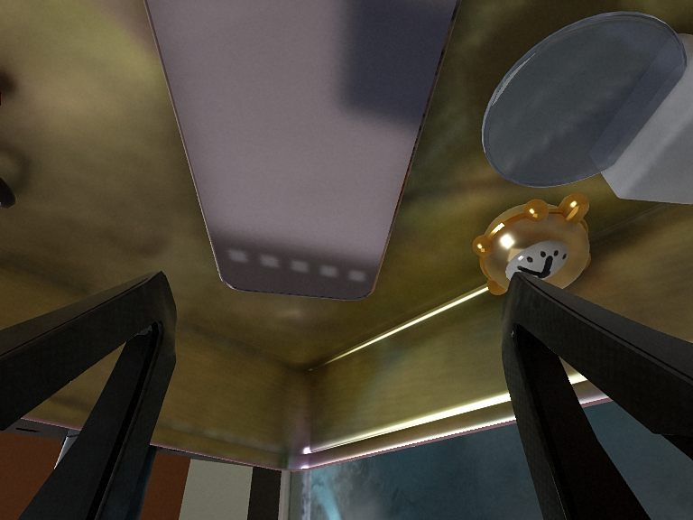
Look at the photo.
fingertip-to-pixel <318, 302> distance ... 12.1 cm
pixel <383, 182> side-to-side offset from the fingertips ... right by 1.5 cm
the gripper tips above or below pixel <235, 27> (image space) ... below
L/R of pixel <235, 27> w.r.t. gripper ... left
